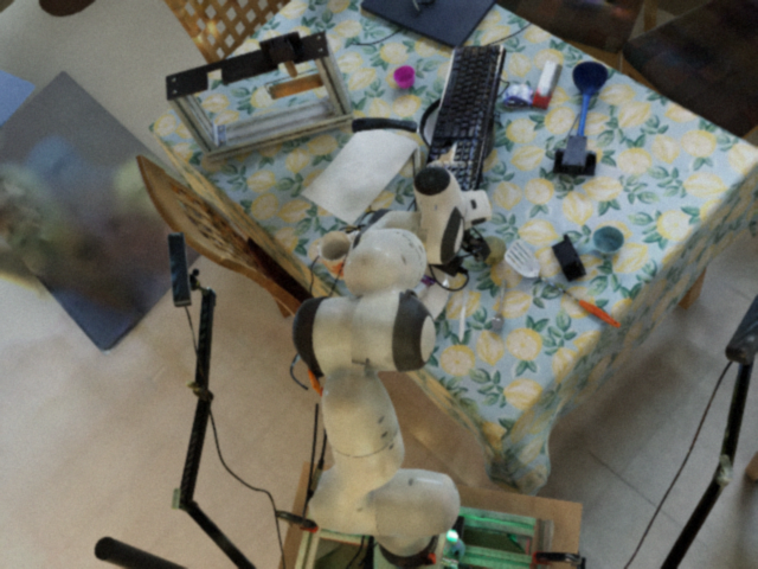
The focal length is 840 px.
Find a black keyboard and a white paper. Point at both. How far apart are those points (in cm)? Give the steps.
Black keyboard: at (462, 100), depth ≈ 208.7 cm
White paper: at (353, 181), depth ≈ 217.0 cm
Gap across the image ≈ 33.3 cm
Depth gap = 217.0 − 208.7 = 8.3 cm
Straight-line distance = √(gap across the image² + depth gap²) = √(33.3² + 8.3²) = 34.3 cm
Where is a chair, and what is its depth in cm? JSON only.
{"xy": [244, 255], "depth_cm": 235.9}
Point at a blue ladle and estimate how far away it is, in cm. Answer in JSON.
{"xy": [596, 74], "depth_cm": 212.5}
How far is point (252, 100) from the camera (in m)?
2.379
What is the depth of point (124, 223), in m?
3.262
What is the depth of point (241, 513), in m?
2.638
